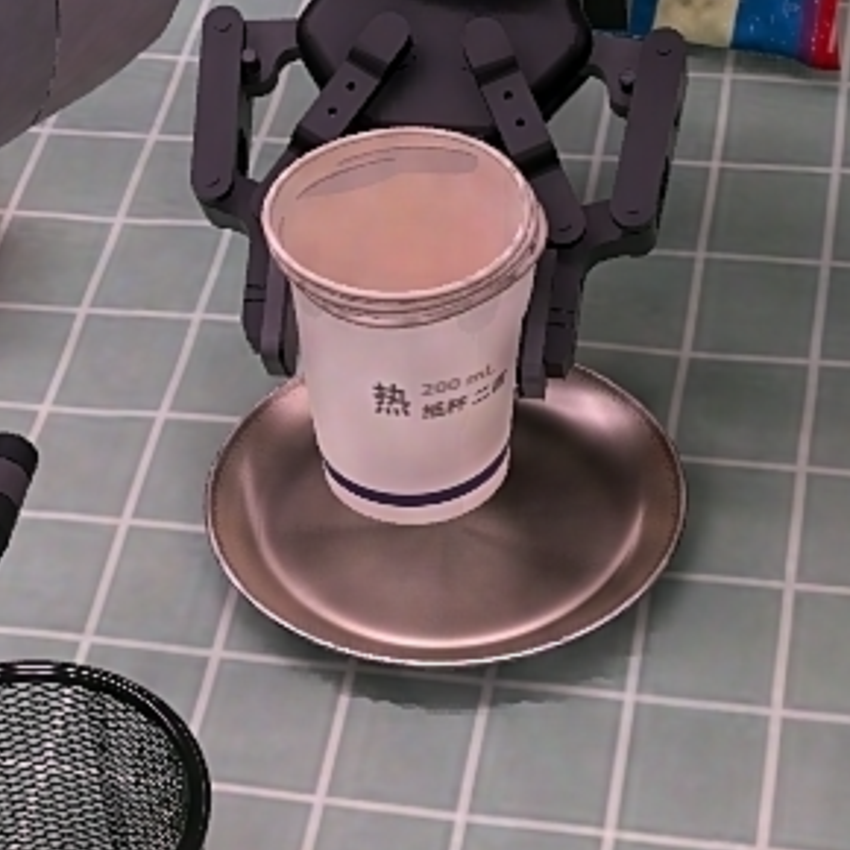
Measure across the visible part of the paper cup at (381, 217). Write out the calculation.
Physical span ≈ 7.2 cm
Opposite edges: (264, 232), (529, 199)
Span in the image = √((529 − 264)² + (232 − 199)²) = 267 px
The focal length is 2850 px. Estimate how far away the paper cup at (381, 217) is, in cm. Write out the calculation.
Distance = focal length × physical span ÷ span in the image = 2850 × 7.2 ÷ 267 = 76.9 cm
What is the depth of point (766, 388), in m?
0.863
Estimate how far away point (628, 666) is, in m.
0.787
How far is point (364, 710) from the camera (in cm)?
78.7
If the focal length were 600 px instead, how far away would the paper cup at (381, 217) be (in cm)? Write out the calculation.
Distance = focal length × physical span ÷ span in the image = 600 × 7.2 ÷ 267 = 16.2 cm
